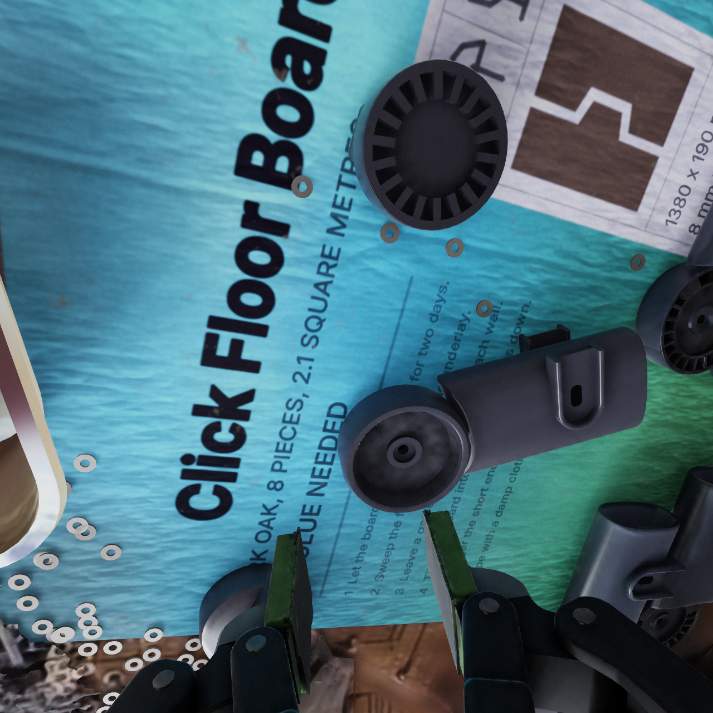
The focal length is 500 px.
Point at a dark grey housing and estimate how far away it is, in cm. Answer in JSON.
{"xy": [593, 382], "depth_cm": 24.8}
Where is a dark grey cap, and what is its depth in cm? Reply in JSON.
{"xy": [449, 126], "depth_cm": 19.8}
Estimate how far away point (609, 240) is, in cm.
26.7
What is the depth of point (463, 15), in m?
0.208
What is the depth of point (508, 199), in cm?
24.2
